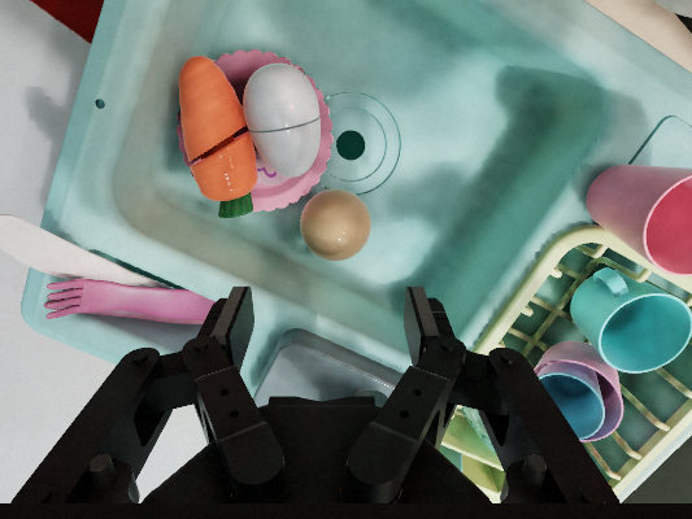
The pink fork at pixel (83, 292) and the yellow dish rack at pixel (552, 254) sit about 24.3 centimeters from each other.
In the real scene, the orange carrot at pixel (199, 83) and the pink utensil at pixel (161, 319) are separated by 13.7 centimeters, point to point.
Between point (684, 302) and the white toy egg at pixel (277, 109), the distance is 23.1 centimeters.
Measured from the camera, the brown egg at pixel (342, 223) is 24.1 centimeters away.
